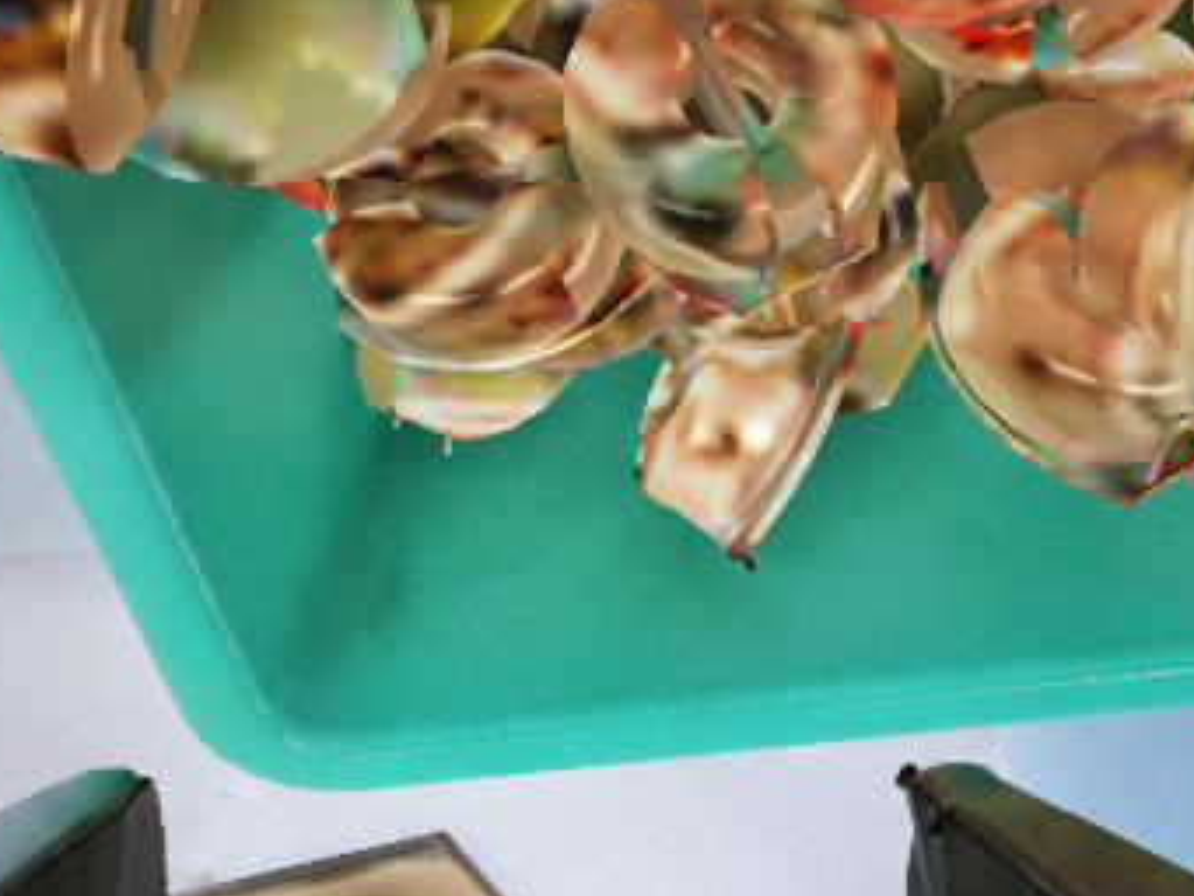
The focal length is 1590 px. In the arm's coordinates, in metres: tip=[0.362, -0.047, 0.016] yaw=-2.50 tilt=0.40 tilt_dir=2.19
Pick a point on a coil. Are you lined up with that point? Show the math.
Coil: pixel (1066, 383)
Going straight down, the gripper lands at: (550, 300)
Error right in the picture ≈ 0.048 m
Error up in the picture ≈ -0.007 m
Picture right, in the arm's axes = (cos(yaw), sin(yaw)) = (cos(-2.50), sin(-2.50)) = (-0.801, -0.598)
Picture up, in the arm's axes = (-sin(yaw), cos(yaw)) = (0.598, -0.801)
Move = error right · picture right + error up · picture up = 0.048 · (-0.801, -0.598) + (-0.007) · (0.598, -0.801) = (-0.043, -0.023) m
Goal = tip + move = (0.362, -0.047) + (-0.043, -0.023) = (0.319, -0.070) m
Distance to move = √((-0.043)² + (-0.023)²) = 0.049 m
Lined up (within 0.02 m)? 0.049 ≥ 0.02, so no
